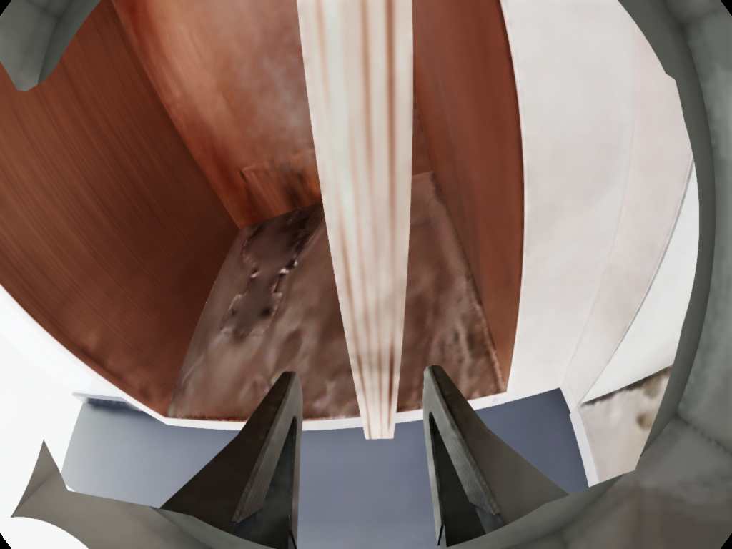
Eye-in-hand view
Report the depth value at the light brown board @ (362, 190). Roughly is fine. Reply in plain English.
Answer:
The camera is separated from the light brown board @ (362, 190) by 5 cm.
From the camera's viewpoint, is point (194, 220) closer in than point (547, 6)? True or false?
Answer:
false
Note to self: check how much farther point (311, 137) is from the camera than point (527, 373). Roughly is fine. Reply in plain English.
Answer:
Behind point (527, 373), at a greater camera distance, sits point (311, 137), by 19 cm.
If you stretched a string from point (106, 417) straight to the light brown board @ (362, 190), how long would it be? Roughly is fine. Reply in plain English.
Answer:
distance from point (106, 417) to the light brown board @ (362, 190) is roughly 200 cm
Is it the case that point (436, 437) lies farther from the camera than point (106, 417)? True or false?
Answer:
false
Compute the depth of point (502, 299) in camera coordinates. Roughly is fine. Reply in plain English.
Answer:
The distance from the camera to point (502, 299) is 14 cm.
